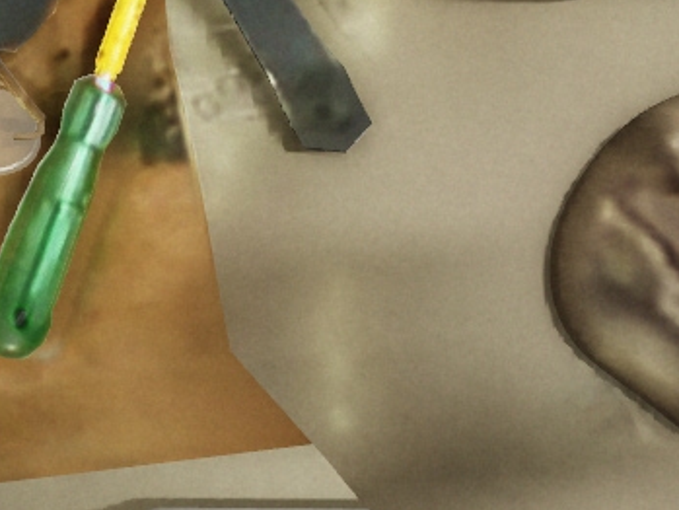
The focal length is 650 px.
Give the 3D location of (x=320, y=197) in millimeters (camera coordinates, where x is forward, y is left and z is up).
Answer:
(266, 9, 23)

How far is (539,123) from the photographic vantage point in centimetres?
27.3

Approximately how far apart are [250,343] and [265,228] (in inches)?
1.87

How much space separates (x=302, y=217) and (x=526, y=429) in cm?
12.6

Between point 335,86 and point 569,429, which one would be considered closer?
point 335,86

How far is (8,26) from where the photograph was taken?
23.3 cm

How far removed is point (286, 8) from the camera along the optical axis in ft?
0.814

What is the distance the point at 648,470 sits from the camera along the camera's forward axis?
289 millimetres

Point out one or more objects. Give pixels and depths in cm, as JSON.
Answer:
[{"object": "green screwdriver", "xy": [39, 226], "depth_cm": 22.8}]

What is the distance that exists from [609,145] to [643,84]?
28 mm

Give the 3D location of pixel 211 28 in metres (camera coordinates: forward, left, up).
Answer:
(0.259, 0.052, 0.092)

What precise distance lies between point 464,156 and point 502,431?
0.370 ft

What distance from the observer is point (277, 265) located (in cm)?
26.5

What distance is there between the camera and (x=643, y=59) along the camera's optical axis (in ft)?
0.905

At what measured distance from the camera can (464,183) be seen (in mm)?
271

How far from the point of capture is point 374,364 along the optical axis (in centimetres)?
27.0
